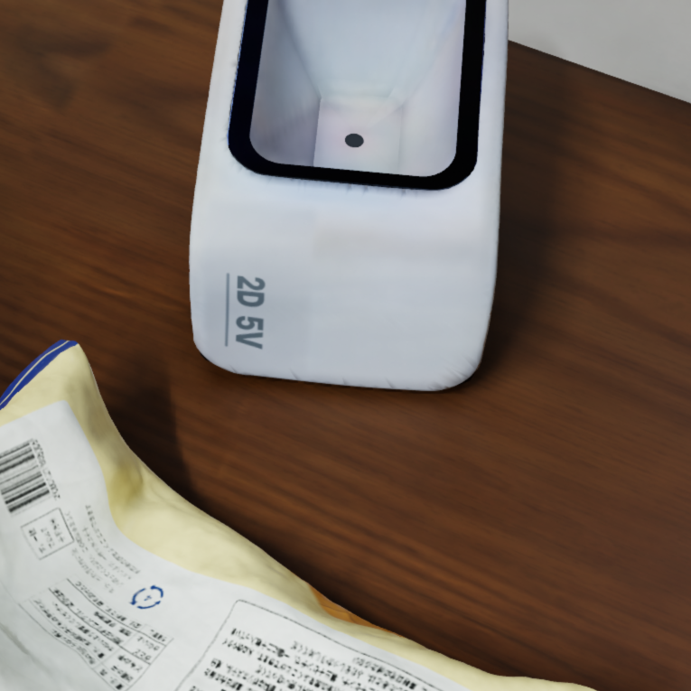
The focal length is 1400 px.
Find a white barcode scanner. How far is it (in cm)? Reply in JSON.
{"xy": [372, 121], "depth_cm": 45.7}
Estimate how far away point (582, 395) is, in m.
0.444
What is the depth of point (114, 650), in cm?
33.3
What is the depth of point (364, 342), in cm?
42.0
